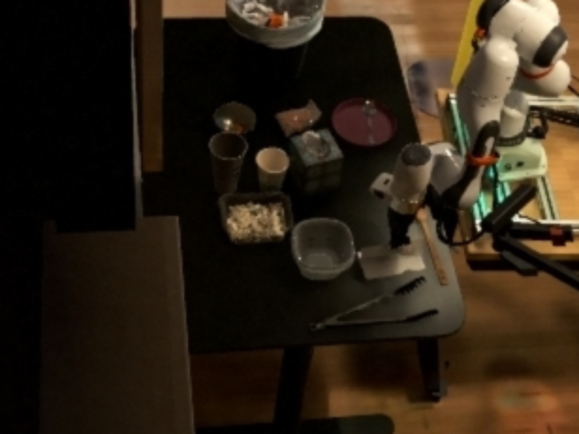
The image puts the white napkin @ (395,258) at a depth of 303 cm.
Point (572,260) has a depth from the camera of 305 cm.
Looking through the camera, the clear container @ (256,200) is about 305 cm away.
